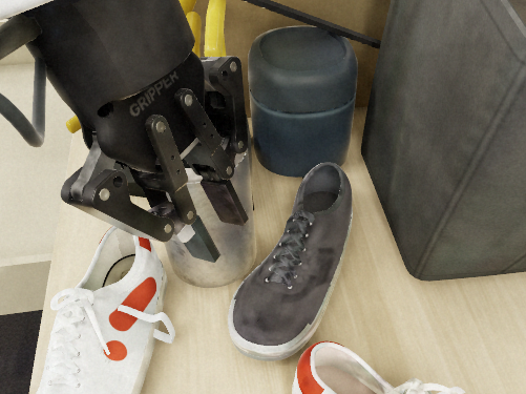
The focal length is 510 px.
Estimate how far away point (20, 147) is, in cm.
96.4
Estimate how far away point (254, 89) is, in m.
0.604
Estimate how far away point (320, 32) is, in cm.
63.6
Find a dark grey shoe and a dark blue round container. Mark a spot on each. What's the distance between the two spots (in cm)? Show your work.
Dark grey shoe: at (280, 324), depth ≈ 49.2 cm
Dark blue round container: at (299, 154), depth ≈ 64.4 cm
Difference in the image plane ≈ 19.5 cm
Depth difference = 64.4 - 49.2 = 15.2 cm
Straight-line distance = √(difference in the image plane² + depth difference²) = √(19.5² + 15.2²) = 24.7 cm
